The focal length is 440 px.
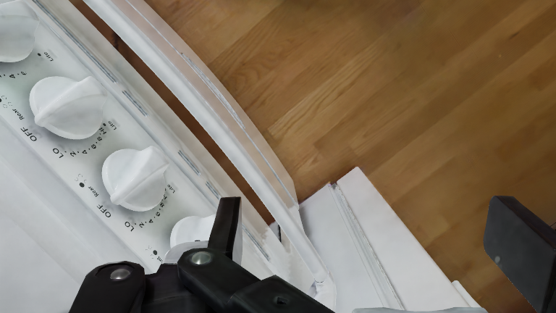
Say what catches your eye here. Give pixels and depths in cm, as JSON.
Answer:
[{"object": "white panel", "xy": [373, 214], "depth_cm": 88.6}, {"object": "knob", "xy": [126, 177], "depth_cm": 31.6}]

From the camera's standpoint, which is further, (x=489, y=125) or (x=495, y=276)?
(x=495, y=276)

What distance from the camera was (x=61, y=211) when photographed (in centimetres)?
28.7

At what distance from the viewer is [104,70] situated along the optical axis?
16.59 inches

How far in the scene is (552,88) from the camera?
4.022 feet

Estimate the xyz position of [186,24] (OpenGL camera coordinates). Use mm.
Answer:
(-235, 339, -1136)

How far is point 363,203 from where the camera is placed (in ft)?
3.158

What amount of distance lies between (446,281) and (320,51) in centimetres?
73.9

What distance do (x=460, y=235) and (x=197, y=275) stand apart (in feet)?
4.410

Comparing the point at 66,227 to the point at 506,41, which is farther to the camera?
the point at 506,41

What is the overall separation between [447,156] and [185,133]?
0.947m

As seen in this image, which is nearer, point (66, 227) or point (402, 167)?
point (66, 227)

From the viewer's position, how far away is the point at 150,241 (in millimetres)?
330

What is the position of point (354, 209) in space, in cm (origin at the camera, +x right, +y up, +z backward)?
(16.7, -11.6, -96.5)

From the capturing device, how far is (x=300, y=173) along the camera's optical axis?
1240mm

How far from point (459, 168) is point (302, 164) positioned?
1.479 ft

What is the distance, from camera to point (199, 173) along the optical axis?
45.4 cm

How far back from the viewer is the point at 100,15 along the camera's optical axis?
0.394 m
